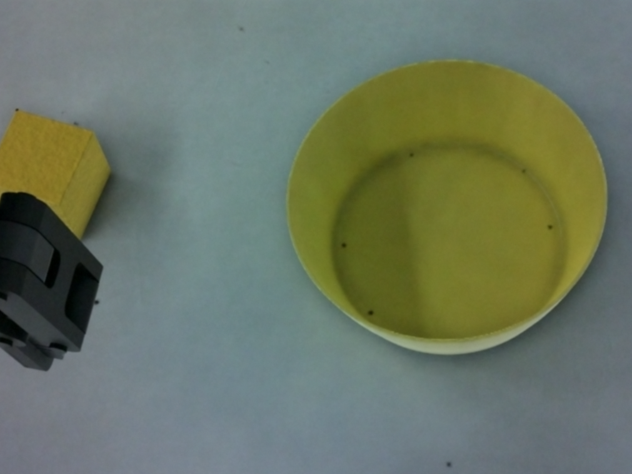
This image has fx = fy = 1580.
line length the surface at (138, 301) to the yellow bowl at (482, 162): 14.9 centimeters
the yellow bowl at (482, 162) depth (from camera): 63.5 centimeters
the surface at (394, 48) depth from viewpoint: 66.6 centimeters
3D distance between the surface at (394, 48) and the surface at (596, 45): 8.4 centimeters
closest between the surface at (138, 301) and the surface at (35, 325): the surface at (35, 325)
the surface at (277, 468) camera depth: 59.3 centimeters
